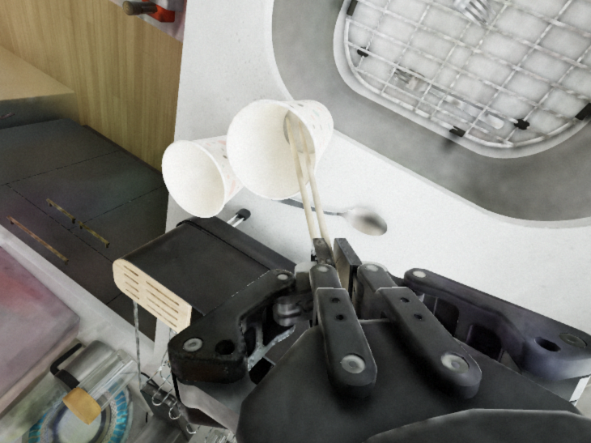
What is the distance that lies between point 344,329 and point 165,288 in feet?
0.820

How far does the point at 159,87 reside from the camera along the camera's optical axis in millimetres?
1511

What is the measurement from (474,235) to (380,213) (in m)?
0.100

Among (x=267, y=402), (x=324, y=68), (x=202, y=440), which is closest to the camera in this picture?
(x=267, y=402)

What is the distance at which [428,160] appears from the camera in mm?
387

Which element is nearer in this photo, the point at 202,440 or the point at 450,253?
the point at 450,253

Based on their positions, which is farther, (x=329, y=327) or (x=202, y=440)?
(x=202, y=440)

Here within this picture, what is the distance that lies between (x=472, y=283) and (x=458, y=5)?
370 mm

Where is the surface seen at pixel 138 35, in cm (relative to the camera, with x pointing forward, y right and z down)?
(142.5, -80.0, -92.8)

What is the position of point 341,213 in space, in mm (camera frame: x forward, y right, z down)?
(369, 56, -8)

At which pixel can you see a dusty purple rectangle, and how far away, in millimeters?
(6, 333), 872 millimeters

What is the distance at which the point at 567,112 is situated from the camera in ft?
1.423

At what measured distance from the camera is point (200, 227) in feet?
1.202

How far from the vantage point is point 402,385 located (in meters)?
0.072

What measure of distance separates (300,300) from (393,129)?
387 millimetres

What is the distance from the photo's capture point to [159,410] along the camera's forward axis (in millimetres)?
1017

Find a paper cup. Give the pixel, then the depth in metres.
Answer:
(197,168), 0.361 metres

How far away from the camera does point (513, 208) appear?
0.339m

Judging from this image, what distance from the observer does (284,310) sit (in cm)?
12.0

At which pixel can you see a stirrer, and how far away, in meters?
(308, 163), 0.247 meters
